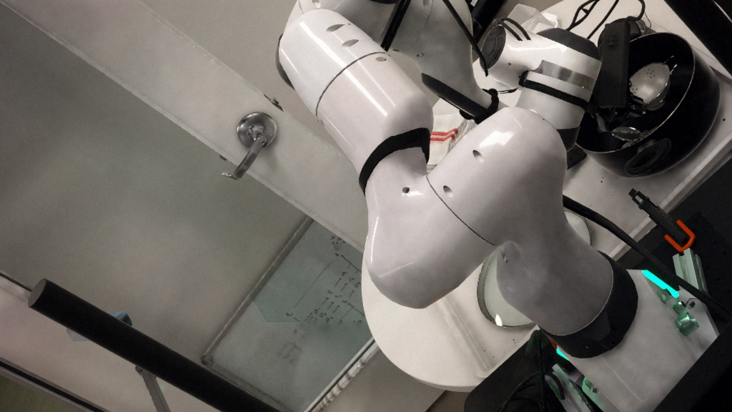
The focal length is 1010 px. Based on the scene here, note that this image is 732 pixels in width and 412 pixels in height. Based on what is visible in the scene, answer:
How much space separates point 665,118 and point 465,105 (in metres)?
0.507

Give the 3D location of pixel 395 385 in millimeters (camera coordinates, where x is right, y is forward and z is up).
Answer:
(83, 2827, -502)

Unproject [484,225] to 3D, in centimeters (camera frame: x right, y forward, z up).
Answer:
(12.1, 103.3, -2.0)

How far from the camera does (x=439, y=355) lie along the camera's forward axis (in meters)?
1.854

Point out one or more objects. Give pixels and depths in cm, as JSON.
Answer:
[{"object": "steel spoon", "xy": [621, 131], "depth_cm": 177.2}, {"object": "steel colander", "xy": [644, 85], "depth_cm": 175.9}]

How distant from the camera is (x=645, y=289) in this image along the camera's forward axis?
117.2 centimetres

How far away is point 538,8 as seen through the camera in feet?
9.343

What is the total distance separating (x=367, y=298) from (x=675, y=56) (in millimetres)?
795

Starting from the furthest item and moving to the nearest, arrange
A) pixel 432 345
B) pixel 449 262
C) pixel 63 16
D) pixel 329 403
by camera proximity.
pixel 329 403, pixel 63 16, pixel 432 345, pixel 449 262

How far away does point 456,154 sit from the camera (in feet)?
3.444

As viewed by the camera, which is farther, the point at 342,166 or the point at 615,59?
the point at 342,166

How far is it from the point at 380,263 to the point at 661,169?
751 mm

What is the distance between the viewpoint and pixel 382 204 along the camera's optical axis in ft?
3.507

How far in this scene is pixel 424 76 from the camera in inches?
55.06

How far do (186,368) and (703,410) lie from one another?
1.413 ft

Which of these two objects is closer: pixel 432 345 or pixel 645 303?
pixel 645 303

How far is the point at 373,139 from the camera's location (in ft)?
3.537

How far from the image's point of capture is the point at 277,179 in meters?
2.438
